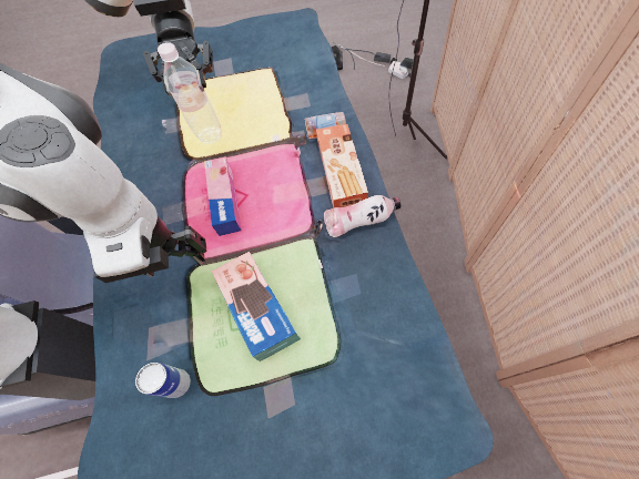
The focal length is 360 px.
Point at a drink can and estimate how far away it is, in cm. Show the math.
Pixel: (172, 383)
Endpoints: (136, 375), (189, 384)
Size in pixels = √((189 − 136)² + (384 − 375)²) = 54 px
Real size ≈ 10.0 cm
Depth = focal length × real size ÷ size in pixels = 360 × 10.0 ÷ 54 = 66.7 cm
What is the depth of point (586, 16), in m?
0.75
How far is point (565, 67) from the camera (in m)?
0.83
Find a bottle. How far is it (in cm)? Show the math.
Pixel: (338, 221)
Endpoints: (326, 225), (394, 204)
Size in pixels = √((394 − 326)² + (225 − 204)²) = 71 px
Real size ≈ 16.8 cm
Depth = focal length × real size ÷ size in pixels = 360 × 16.8 ÷ 71 = 85.2 cm
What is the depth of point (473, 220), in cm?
149.0
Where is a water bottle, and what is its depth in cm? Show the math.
Pixel: (199, 101)
Endpoints: (173, 60), (209, 142)
Size in pixels = √((209 − 173)² + (142 − 60)²) = 90 px
Real size ≈ 19.6 cm
Depth = focal length × real size ÷ size in pixels = 360 × 19.6 ÷ 90 = 78.4 cm
